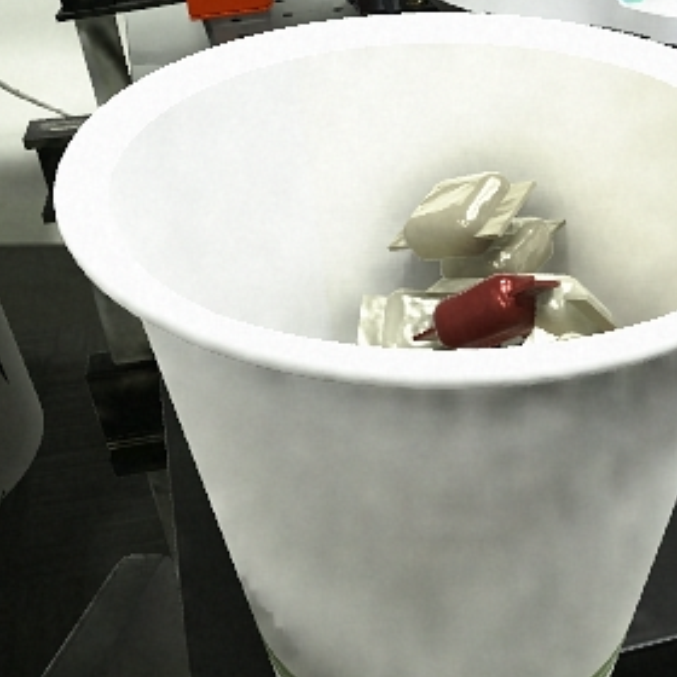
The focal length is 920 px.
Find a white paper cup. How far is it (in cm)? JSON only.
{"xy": [342, 281], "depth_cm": 16.2}
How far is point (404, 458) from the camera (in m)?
0.09
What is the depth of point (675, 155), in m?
0.13
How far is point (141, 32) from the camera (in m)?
0.49
